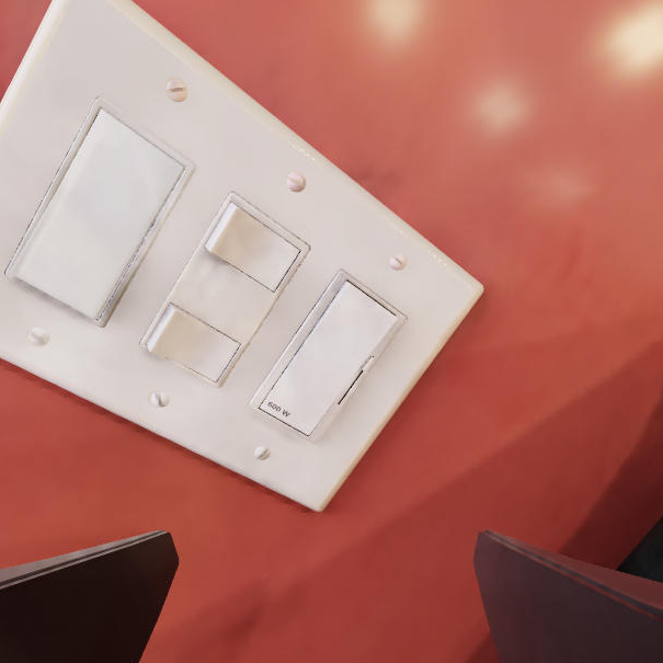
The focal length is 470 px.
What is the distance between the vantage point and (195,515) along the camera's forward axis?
0.20 meters

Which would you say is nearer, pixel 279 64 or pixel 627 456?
pixel 279 64

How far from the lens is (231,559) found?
21.0 cm

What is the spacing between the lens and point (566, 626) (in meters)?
0.06

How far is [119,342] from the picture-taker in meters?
0.18

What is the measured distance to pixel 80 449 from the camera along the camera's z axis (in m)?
0.19

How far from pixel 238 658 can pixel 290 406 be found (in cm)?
14.3

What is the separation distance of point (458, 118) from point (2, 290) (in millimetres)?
173

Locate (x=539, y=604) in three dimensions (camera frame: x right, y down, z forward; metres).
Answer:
(0.035, 0.045, 0.069)

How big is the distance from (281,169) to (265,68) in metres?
0.03

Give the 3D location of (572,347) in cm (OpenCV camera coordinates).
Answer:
(11.4, 1.0, 21.2)

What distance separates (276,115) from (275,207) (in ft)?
0.10

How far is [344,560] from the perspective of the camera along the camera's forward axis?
219 mm

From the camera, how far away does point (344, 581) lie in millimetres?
221

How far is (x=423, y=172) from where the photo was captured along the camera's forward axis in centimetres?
18.7

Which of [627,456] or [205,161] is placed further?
[627,456]
